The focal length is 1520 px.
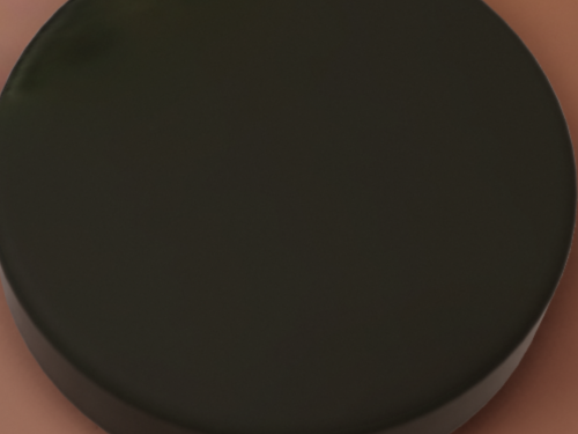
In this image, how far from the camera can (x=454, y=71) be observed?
0.311m

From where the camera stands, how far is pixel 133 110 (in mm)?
301

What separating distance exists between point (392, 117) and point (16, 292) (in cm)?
8.0

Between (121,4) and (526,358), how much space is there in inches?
4.37

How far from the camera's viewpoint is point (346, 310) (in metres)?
0.284

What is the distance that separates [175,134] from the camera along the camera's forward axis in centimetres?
29.8

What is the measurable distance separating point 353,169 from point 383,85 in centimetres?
2.1

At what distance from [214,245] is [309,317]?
2.3cm

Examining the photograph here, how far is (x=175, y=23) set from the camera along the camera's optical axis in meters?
0.312

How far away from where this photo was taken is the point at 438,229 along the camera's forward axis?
293mm

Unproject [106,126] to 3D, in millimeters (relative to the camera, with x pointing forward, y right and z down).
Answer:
(300, -35, -18)

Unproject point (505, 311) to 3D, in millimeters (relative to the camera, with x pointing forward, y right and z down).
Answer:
(287, 41, 18)

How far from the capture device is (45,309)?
28.3 cm

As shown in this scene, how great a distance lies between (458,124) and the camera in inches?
11.98

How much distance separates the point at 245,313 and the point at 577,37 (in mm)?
121

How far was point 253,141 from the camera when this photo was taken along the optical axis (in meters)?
0.298

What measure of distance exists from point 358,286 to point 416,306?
0.038ft

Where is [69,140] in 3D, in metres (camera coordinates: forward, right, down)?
(0.298, -0.042, -0.015)
